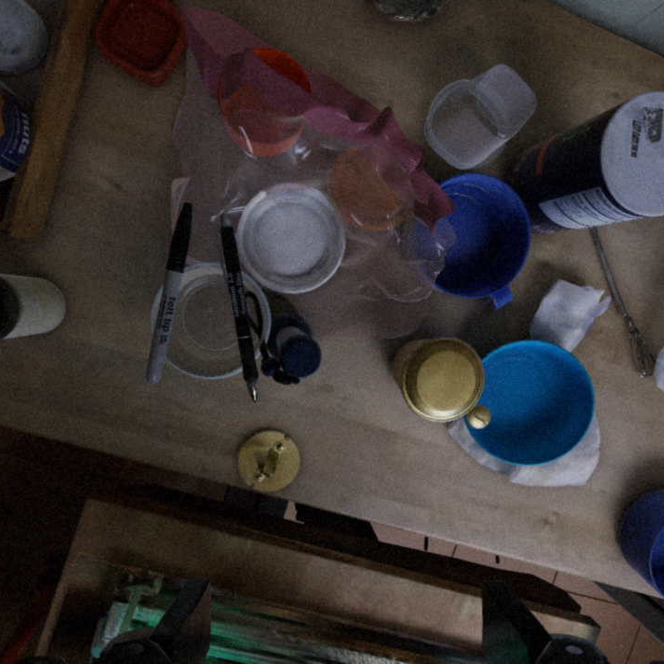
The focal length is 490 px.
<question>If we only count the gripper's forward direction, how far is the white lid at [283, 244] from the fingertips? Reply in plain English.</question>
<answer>26.7 centimetres from the fingertips.</answer>
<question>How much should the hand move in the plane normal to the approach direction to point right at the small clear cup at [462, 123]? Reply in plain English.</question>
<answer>That's 10.5 centimetres right and 27.3 centimetres up.</answer>
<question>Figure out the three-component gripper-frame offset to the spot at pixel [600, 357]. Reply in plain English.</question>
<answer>Move the gripper 27.6 centimetres right, 8.0 centimetres up and 33.3 centimetres forward.</answer>
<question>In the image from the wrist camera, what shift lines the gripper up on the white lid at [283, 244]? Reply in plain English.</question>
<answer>Shift it 4.6 centimetres left and 18.2 centimetres up.</answer>
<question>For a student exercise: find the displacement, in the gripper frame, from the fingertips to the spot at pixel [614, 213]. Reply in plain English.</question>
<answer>I'd say 20.5 centimetres right, 18.6 centimetres up and 18.2 centimetres forward.</answer>
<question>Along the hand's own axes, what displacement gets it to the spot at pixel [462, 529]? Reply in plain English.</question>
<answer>In the end effector's own frame, reaching the spot at pixel [462, 529] takes a move of 13.2 centimetres right, 9.6 centimetres down and 33.8 centimetres forward.</answer>
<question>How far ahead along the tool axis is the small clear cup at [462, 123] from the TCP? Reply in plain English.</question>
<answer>That'd be 22.2 centimetres.</answer>
